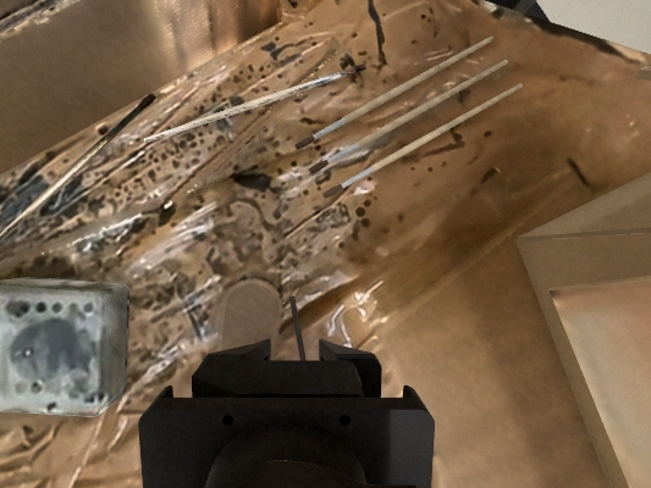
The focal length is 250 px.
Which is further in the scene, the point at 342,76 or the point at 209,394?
the point at 342,76

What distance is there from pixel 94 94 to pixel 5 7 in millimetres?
52

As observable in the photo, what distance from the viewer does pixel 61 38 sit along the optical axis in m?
0.124

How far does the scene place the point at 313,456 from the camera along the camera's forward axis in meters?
0.074

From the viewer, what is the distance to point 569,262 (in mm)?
178

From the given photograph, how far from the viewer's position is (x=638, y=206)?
0.167 meters

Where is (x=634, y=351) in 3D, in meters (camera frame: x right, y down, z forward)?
(0.116, 0.042, 0.110)

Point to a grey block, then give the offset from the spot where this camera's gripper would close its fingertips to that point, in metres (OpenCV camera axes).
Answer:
(48,323), offset (-0.157, -0.026, -0.044)

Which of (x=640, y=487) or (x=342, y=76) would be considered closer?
(x=640, y=487)

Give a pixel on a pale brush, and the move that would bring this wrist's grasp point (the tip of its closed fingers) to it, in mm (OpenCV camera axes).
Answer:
(373, 168), offset (59, -136, 8)

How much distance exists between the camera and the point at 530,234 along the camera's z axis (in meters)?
0.201

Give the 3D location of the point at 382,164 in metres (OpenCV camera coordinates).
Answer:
(0.040, -0.061, 0.197)

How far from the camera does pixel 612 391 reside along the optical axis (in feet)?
0.384

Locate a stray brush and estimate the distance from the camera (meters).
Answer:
(62, 181), 0.171 meters

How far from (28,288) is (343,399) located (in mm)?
211

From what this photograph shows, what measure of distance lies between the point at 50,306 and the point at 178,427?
14.7cm

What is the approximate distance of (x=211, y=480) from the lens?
0.073 meters

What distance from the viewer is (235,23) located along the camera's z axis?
17.7 centimetres

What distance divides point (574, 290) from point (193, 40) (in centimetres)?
26.4

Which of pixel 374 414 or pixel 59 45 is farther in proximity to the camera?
pixel 59 45
